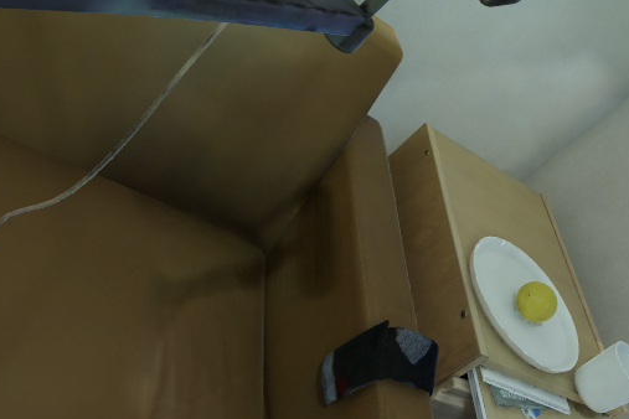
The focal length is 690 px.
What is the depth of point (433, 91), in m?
1.60
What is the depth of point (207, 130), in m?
1.14
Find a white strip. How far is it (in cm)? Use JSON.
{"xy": [491, 374], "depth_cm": 107.2}
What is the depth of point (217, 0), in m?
0.37
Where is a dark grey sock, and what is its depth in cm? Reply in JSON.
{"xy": [419, 366], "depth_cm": 93.7}
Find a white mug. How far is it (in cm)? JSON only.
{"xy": [618, 386], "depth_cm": 110.5}
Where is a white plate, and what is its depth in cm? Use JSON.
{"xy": [500, 259], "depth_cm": 125.4}
